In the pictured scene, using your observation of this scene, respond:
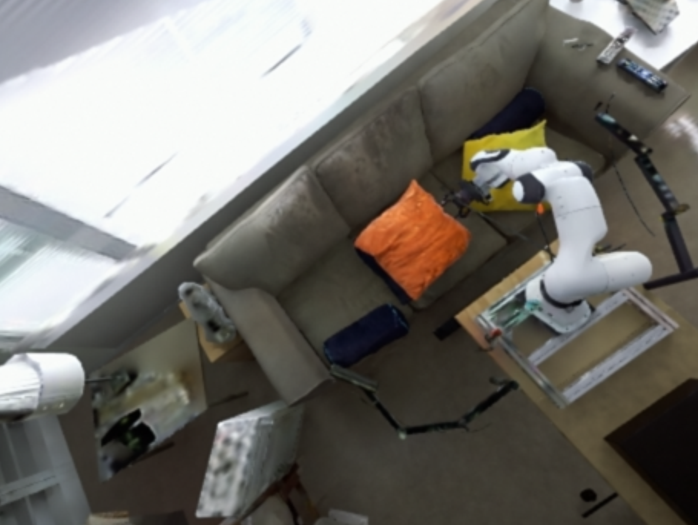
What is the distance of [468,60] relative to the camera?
5.629 ft

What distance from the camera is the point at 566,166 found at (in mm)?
1259

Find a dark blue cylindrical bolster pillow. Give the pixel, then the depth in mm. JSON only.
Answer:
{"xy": [349, 349], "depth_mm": 1653}

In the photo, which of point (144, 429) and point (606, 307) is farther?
point (144, 429)

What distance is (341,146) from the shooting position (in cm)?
162.2

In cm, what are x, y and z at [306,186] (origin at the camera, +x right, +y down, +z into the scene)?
(-22.8, -35.3, 161.0)

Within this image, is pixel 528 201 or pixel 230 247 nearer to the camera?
pixel 528 201

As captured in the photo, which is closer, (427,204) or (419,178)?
(427,204)

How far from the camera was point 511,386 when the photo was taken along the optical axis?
129.2 centimetres

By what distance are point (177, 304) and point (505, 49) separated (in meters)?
2.486

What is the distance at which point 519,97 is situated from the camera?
192.2 cm

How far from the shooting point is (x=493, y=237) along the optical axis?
1.926 m

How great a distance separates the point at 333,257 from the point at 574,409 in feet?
3.943

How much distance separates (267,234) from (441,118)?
3.299 ft

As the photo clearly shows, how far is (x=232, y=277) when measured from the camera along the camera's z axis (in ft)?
5.208

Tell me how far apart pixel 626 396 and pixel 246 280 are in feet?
5.117

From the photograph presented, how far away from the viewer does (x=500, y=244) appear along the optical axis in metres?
1.920

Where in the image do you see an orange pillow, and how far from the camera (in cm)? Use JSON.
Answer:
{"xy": [422, 255], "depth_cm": 159.4}

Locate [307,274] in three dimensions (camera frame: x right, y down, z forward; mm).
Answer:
(-266, 69, 1930)
